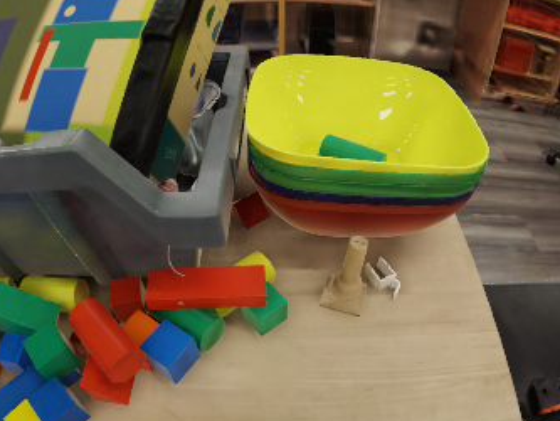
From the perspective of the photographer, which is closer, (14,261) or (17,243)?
(17,243)

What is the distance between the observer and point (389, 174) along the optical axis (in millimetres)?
265

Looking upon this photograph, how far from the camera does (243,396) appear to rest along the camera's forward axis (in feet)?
0.866

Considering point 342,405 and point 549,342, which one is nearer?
point 342,405

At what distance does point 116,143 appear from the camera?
261 mm

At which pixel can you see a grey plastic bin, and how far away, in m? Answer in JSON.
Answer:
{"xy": [83, 218], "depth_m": 0.259}

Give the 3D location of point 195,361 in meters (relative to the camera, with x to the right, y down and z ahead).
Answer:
(-0.063, 0.112, 0.281)

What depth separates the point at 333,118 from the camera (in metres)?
0.426

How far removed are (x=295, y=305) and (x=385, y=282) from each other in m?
0.081

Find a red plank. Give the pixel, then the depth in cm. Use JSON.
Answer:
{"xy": [170, 287], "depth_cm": 28.1}

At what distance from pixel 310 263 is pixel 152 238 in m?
0.162

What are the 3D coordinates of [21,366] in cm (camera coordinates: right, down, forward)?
(-20.2, 11.6, 24.9)

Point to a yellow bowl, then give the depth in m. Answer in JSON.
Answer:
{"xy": [357, 111], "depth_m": 0.424}

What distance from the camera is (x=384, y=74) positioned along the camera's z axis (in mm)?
411

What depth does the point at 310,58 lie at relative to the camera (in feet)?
1.331

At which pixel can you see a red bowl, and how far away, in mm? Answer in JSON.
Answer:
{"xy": [332, 221], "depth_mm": 309}

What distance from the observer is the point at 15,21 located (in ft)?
0.897

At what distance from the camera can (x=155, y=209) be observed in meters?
0.224

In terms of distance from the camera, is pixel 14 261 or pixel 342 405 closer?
pixel 342 405

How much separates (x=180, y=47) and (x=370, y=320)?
0.257m

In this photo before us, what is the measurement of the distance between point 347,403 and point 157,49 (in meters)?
0.285
